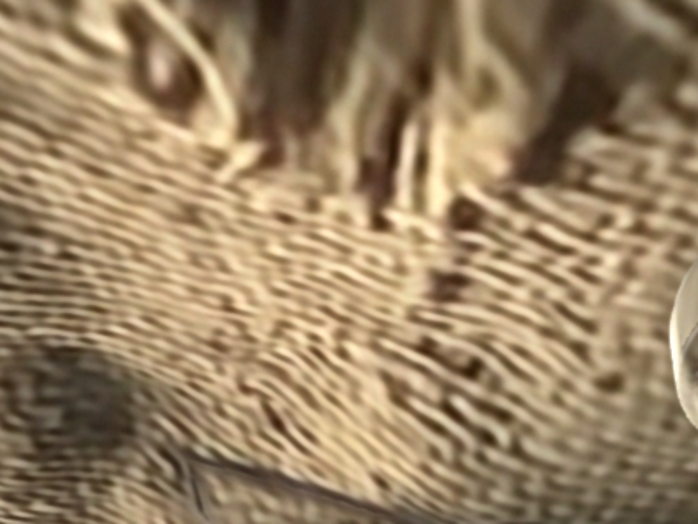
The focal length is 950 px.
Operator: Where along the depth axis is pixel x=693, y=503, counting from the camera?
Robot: About 0.157 metres
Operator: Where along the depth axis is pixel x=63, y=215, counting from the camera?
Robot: About 0.130 metres
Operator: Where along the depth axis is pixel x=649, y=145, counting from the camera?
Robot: About 0.109 metres
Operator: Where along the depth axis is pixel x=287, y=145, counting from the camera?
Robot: About 0.110 metres
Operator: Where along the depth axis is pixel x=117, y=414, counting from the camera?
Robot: About 0.179 metres
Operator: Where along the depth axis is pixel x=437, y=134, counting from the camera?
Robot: About 0.107 metres
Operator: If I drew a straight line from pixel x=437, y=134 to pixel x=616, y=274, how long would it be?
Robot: About 0.036 metres
